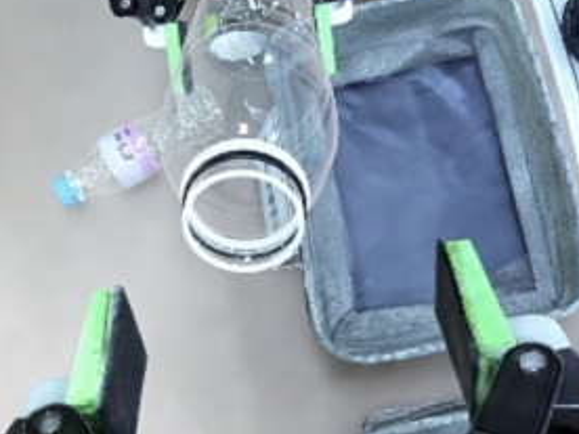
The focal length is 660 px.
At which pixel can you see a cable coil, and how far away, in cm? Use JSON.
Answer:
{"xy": [575, 40], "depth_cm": 74.7}

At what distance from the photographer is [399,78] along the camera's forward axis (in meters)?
0.619

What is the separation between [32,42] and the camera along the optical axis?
0.653 m

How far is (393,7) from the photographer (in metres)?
0.535

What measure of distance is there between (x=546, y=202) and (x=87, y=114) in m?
0.445

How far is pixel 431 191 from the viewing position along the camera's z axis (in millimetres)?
594

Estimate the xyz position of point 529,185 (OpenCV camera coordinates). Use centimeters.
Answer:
(22.1, -2.6, 58.1)

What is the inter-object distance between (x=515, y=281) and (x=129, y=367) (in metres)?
0.484

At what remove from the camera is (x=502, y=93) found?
1.969ft

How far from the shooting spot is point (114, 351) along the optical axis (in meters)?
0.133

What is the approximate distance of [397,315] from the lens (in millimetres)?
564

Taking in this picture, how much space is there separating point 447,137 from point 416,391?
0.768 ft

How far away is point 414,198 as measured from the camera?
23.38 inches

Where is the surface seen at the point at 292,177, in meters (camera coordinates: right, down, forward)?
(0.001, -0.013, 0.209)

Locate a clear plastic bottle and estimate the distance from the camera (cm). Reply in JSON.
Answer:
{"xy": [236, 55], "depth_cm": 24.0}
